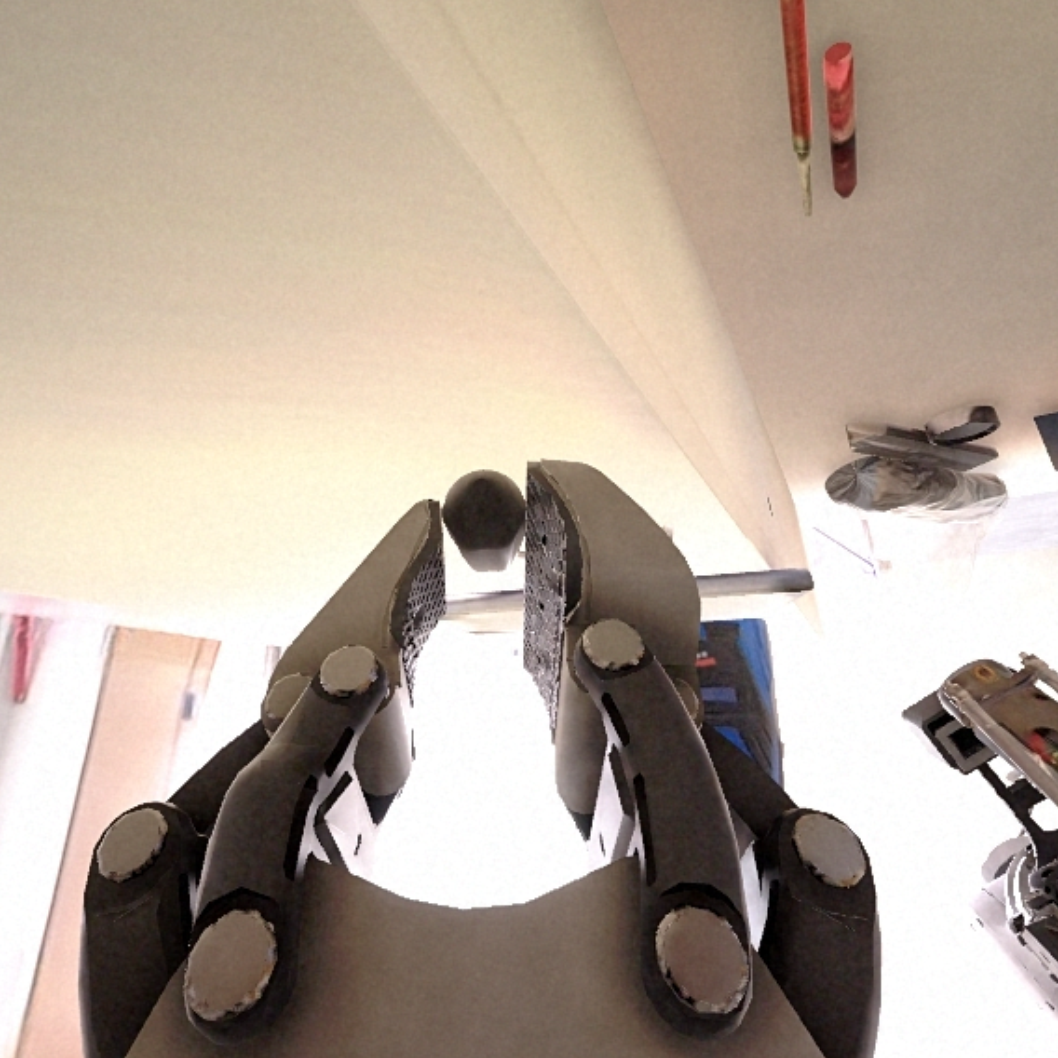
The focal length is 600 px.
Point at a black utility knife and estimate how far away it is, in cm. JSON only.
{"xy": [958, 459], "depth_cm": 50.0}
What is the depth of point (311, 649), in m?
0.10
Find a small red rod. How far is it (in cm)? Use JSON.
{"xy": [846, 133], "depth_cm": 22.0}
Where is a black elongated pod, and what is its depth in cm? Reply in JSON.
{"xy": [494, 539], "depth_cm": 12.5}
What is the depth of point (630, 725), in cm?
7.1
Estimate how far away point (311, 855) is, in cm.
6.7
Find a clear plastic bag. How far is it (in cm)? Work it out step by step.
Position in the image: (898, 531)
Opposite edges: (875, 573), (1003, 515)
Span in the image = √((1003 - 875)² + (573 - 515)²) = 141 px
Real span ≈ 11.5 cm
Distance from the camera = focal length · real span / span in the image = 600 · 11.5 / 141 = 48.9 cm
